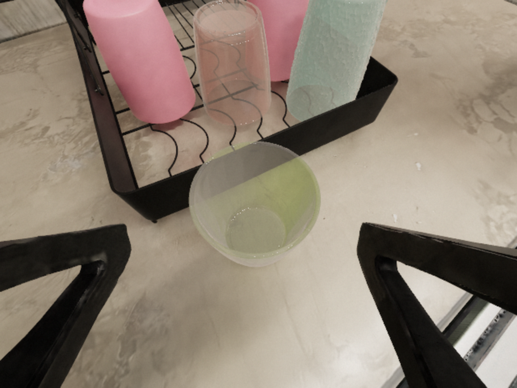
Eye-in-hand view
Q: how far sideways is the opaque pink cup near (x=156, y=72) from the tool tip
Roughly is fine. Tell me briefly.
A: 0.09 m to the left or so.
Q: For alignment with the clear pink cup near (x=223, y=34), what lateral step should the arm take? Roughly is fine. Tell me briefly.
A: 0.02 m to the left or so.
Q: How far are the tips of the gripper jaws from the black dish rack near (x=161, y=191)? Roughly is fine. Answer in a sentence.
A: I estimate 0.11 m.
